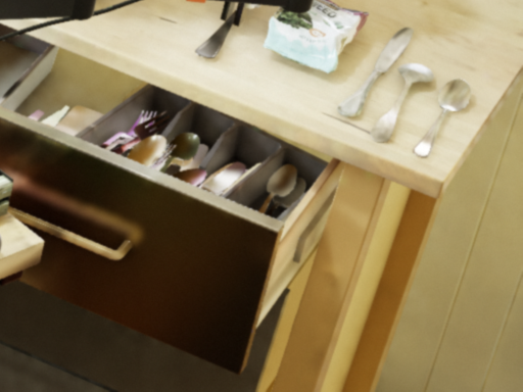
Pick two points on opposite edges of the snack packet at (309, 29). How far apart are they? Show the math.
Actual size ~ 9.5 cm
Edge pixels: (271, 16), (347, 42)
Size in the image = sqrt((347 - 271)**2 + (42 - 16)**2) = 80 px
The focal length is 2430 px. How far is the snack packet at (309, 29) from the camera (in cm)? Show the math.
Distance = focal length * actual size / size in the image = 2430 * 9.5 / 80 = 288.6 cm
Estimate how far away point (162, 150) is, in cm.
285.0
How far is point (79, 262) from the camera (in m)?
2.660
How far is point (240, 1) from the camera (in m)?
2.106
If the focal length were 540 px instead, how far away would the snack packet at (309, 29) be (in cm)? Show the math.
Distance = focal length * actual size / size in the image = 540 * 9.5 / 80 = 64.1 cm
